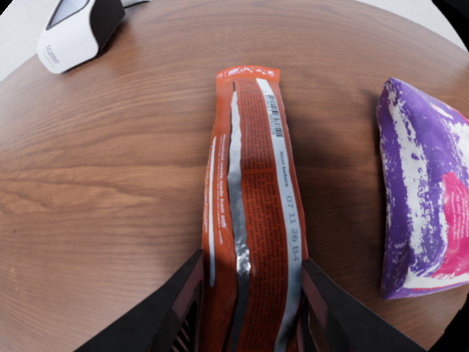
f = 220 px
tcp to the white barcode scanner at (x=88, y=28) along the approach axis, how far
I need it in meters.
The gripper's remaining advance to be level with the white barcode scanner at (x=88, y=28) is 0.142m.
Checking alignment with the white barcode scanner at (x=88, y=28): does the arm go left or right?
Aligning the TCP with the white barcode scanner at (x=88, y=28) requires a shift to the left.
